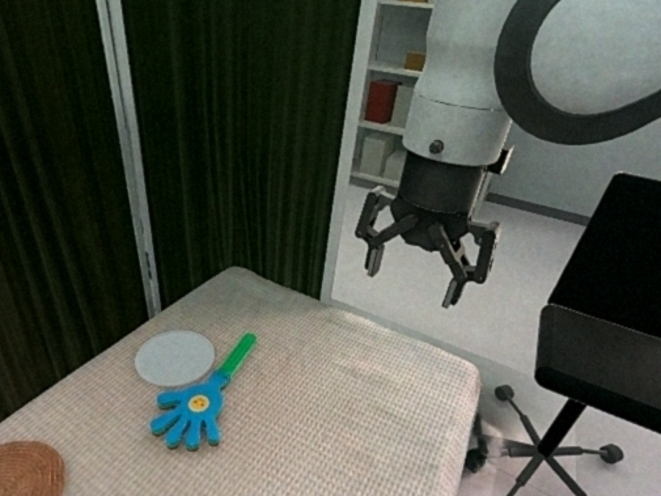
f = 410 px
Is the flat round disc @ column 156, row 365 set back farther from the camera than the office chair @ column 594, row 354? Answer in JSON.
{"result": false}
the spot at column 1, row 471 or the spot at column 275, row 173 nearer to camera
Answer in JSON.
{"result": "spot at column 1, row 471"}
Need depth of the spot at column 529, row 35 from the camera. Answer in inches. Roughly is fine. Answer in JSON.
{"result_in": 10}
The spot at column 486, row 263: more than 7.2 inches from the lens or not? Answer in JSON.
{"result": true}
